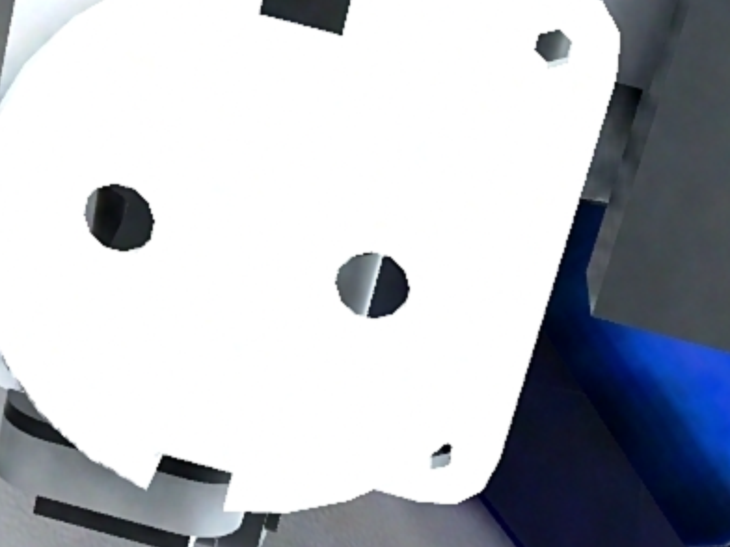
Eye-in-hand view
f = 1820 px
Check whether the distance from the camera to the surface at (108,451) exceeds 6.2 centimeters.

yes

Say the depth of the white flanged housing at (136,339). (in cm)

13.4

From the surface at (177,397), how far is the white flanged housing at (136,339)? (in cm)

0.5

